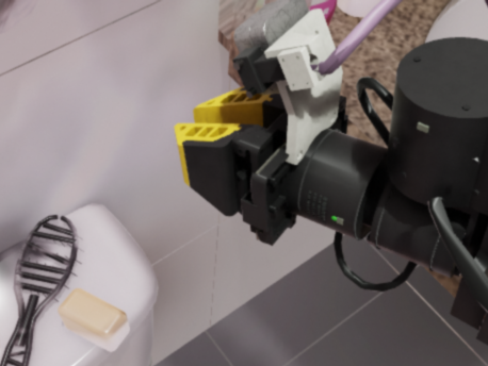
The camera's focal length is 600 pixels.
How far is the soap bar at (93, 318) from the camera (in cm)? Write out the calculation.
Real size ≈ 7.0 cm
Edge pixels: (63, 303), (125, 336)
Size in pixels = √((125 − 63)² + (336 − 303)²) = 70 px
Depth = focal length × real size ÷ size in pixels = 600 × 7.0 ÷ 70 = 60.0 cm
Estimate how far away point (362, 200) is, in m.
0.33
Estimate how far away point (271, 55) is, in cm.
30.4
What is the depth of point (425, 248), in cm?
32.0
